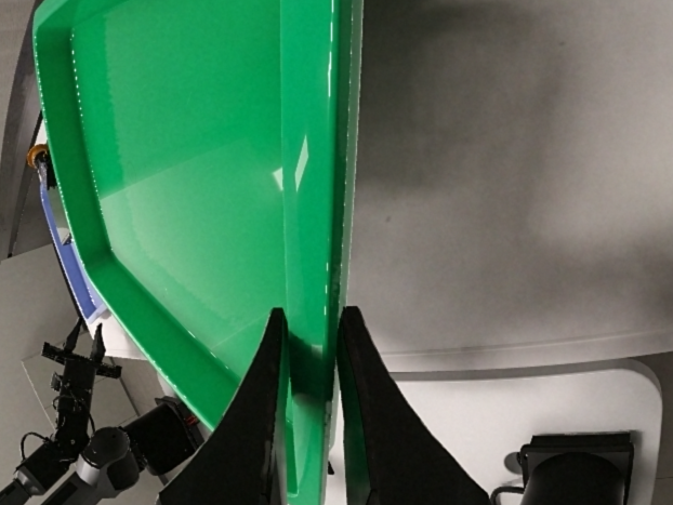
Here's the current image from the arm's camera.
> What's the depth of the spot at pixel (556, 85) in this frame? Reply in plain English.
That's 16.8 centimetres.
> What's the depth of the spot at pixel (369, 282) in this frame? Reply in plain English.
That's 27.6 centimetres.
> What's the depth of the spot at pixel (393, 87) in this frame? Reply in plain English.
That's 22.2 centimetres.
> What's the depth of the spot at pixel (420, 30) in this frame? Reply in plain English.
That's 20.0 centimetres.
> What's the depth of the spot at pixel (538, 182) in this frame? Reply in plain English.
That's 19.0 centimetres.
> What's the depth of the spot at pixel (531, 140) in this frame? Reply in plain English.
That's 18.5 centimetres.
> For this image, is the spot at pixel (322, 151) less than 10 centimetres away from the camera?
Yes
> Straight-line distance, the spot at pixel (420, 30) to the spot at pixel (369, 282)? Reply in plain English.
Straight line: 17.0 centimetres.
